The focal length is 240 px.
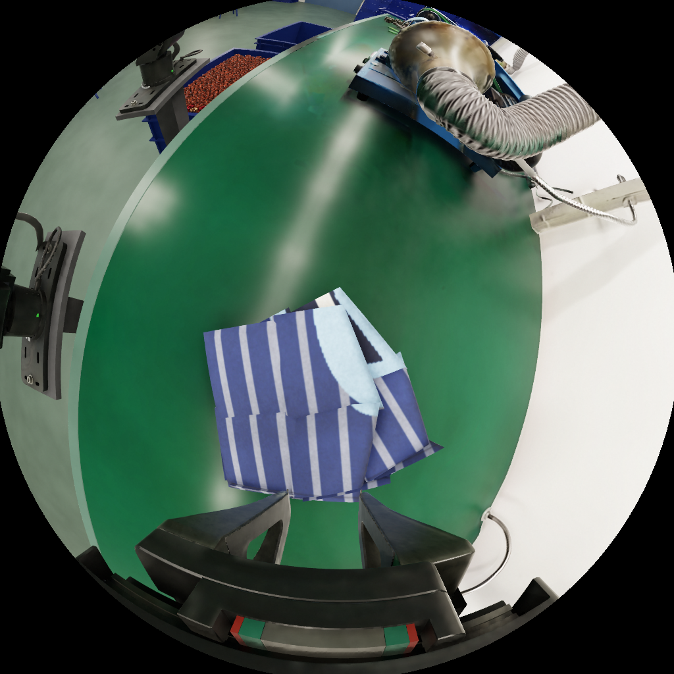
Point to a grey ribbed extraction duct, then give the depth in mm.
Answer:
(474, 131), 150 mm

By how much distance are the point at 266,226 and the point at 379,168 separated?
7.69 inches

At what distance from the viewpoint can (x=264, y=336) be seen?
7.16 inches

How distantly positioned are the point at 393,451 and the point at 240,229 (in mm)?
264

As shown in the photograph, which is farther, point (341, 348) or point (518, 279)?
point (518, 279)

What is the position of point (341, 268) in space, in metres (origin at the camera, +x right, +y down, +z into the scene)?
(0.005, -0.079, 0.263)

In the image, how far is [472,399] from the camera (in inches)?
12.88

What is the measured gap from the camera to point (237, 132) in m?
0.221

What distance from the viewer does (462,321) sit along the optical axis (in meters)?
0.320

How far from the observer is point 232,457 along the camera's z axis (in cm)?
18.4

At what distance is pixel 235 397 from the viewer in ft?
0.610

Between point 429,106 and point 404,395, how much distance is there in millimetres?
309

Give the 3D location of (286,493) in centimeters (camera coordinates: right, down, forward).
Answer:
(-2.5, 7.7, 9.6)

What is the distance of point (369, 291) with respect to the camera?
273mm

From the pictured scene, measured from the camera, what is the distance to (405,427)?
0.561ft

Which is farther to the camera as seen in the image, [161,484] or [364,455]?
[161,484]

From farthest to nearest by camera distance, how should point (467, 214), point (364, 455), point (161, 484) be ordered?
1. point (467, 214)
2. point (161, 484)
3. point (364, 455)

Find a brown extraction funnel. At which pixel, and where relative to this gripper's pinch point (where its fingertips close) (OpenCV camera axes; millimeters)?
(431, 94), offset (108, -345, 41)

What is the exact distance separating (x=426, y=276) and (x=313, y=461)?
0.264 meters
